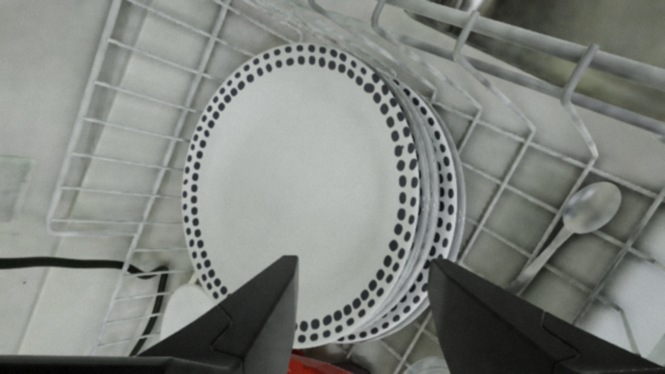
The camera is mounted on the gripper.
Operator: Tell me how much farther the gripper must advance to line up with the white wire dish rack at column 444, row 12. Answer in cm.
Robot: 8.3 centimetres.
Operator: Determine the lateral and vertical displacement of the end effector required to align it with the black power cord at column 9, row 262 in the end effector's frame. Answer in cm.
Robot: 27.7 centimetres to the left and 11.0 centimetres down.
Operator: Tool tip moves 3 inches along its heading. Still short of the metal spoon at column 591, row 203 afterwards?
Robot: Yes.
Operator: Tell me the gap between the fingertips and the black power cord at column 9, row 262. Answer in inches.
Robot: 14.5 inches.
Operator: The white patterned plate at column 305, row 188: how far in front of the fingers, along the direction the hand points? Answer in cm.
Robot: 24.6 centimetres.
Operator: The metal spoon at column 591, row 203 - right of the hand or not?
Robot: Yes.
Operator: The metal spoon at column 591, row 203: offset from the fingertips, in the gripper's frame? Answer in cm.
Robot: 17.7 centimetres to the right, 4.3 centimetres down and 17.0 centimetres forward.
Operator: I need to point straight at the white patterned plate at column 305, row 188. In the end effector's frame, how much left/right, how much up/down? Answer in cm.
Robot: 2.8 centimetres to the left and 5.6 centimetres down.
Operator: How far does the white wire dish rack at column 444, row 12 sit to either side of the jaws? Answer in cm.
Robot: 3.9 centimetres to the right.
